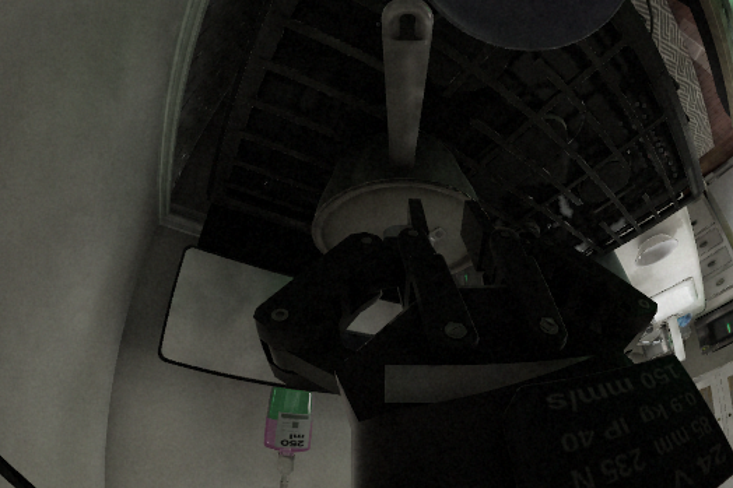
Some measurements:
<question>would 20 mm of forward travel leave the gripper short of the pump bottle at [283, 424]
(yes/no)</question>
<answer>Yes.</answer>
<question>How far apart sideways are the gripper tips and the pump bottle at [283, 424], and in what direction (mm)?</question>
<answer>Left 176 mm.</answer>
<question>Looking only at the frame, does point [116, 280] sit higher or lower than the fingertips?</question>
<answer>Lower.</answer>
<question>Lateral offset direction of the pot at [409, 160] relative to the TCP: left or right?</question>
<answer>Left.</answer>
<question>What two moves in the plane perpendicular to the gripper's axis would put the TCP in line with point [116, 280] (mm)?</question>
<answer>Left 390 mm, down 133 mm.</answer>
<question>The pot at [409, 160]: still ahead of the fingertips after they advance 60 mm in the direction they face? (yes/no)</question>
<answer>Yes.</answer>
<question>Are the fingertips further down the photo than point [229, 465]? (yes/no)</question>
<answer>No.</answer>
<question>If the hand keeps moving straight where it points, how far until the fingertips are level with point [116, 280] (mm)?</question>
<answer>92 mm.</answer>
